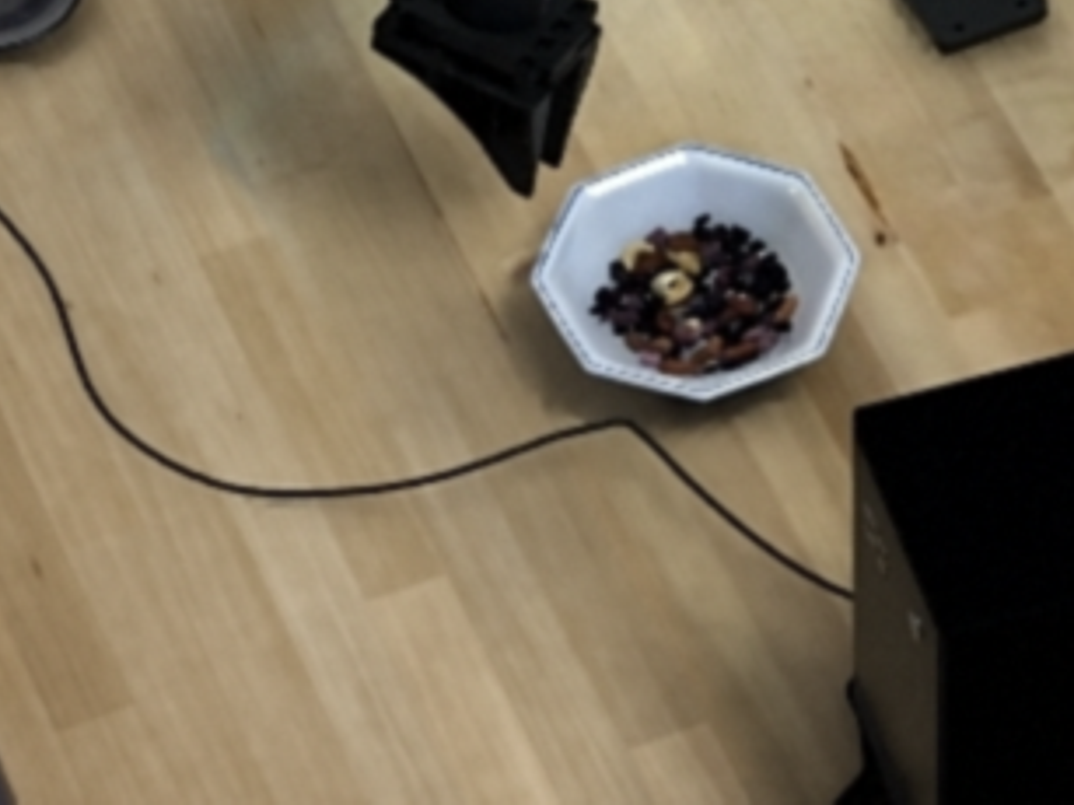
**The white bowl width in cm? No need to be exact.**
I'd put it at 17cm.

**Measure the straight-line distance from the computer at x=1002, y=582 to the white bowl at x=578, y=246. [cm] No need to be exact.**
Just about 50cm.

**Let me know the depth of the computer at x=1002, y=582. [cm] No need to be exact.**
I'd estimate 317cm.

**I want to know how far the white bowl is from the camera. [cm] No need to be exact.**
Somewhere near 360cm.

